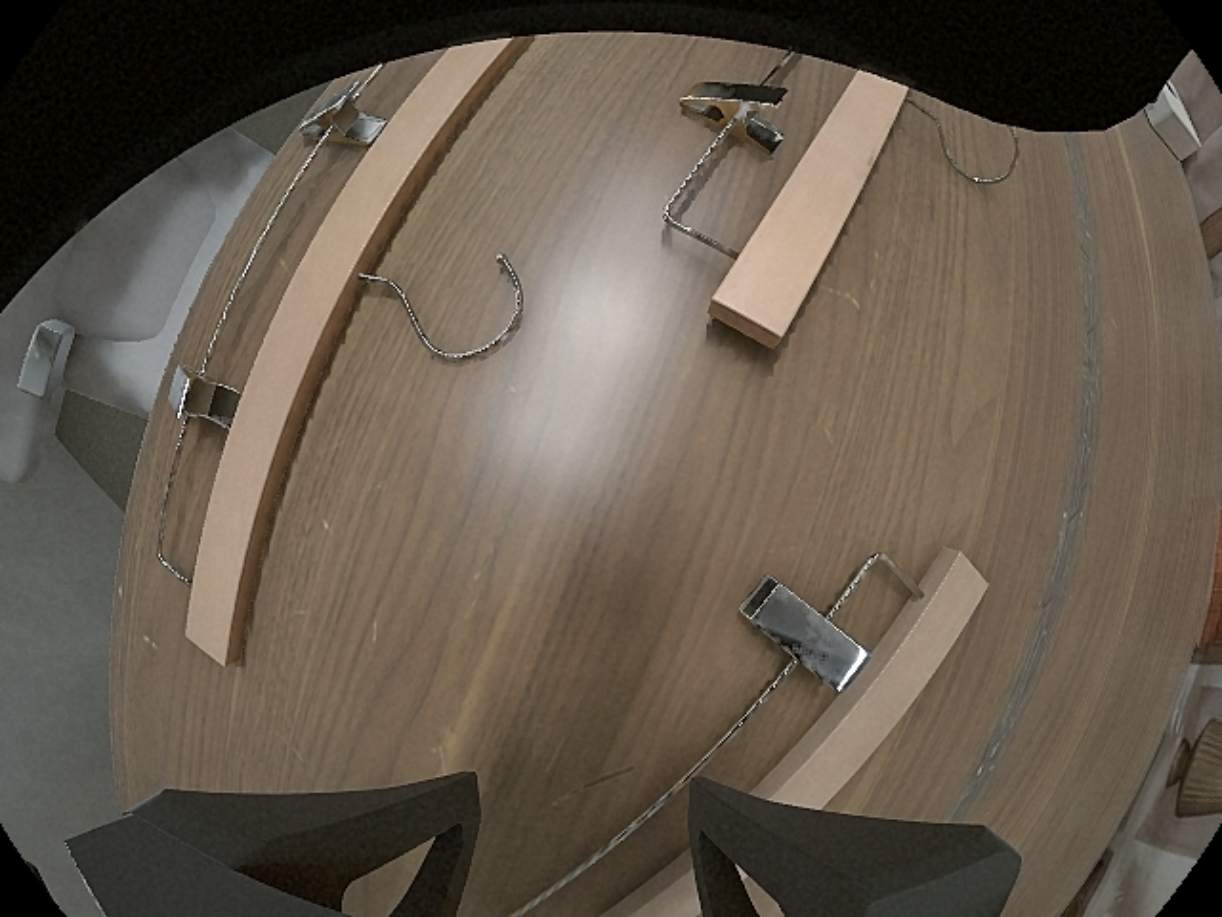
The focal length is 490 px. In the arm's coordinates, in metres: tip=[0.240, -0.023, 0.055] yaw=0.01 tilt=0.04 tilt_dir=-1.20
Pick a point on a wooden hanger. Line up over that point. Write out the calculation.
Wooden hanger: pixel (902, 671)
Where the gripper would land: (591, 685)
Error right in the picture ≈ 0.122 m
Error up in the picture ≈ 0.000 m
Picture right, in the arm's axes = (cos(yaw), sin(yaw)) = (cos(0.01), sin(0.01)) = (1.000, 0.010)
Picture up, in the arm's axes = (-sin(yaw), cos(yaw)) = (-0.010, 1.000)
Move = error right × picture right + error up × picture up = 0.122 × (1.000, 0.010) + 0.000 × (-0.010, 1.000) = (0.122, 0.001) m
New position = tip + move = (0.240, -0.023) + (0.122, 0.001) = (0.362, -0.022) m
Length of the move = √(0.122² + 0.001²) = 0.122 m
Already lined up (within 0.02 m)? 0.122 ≥ 0.02, so no
